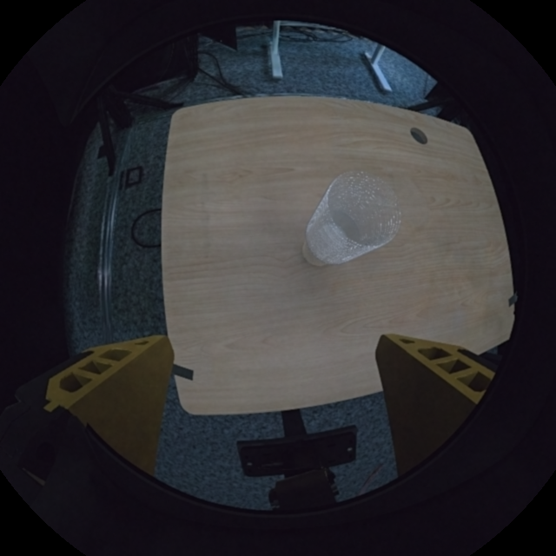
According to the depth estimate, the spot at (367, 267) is 36.4 cm from the camera.
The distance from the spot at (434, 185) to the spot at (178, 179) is 50.8 cm.
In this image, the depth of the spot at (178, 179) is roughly 36.0 cm.
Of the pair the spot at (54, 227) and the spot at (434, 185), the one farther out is the spot at (54, 227).
